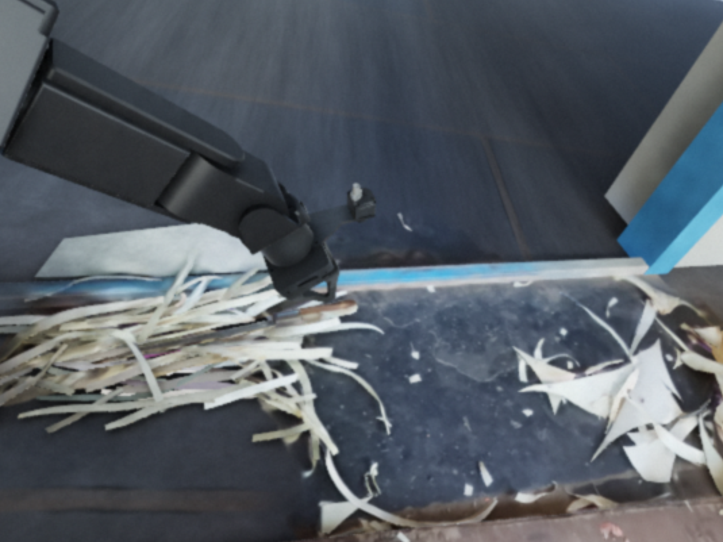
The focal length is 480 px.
the thin cream strip at column 110, row 331 depth value (cm) ... 60.8
depth to the spot at column 611, row 430 (cm) ... 63.7
direct distance the spot at column 611, row 430–the thin cream strip at column 110, row 331 (cm) ... 67.0
camera range to the spot at column 196, row 212 (cm) ... 41.8
the spot at column 118, row 285 distance from viewpoint (cm) ... 64.6
closer to camera (the spot at column 680, row 89 vs the spot at column 625, row 429) ... spot at column 625, row 429
the spot at column 216, row 308 distance from viewpoint (cm) ... 64.6
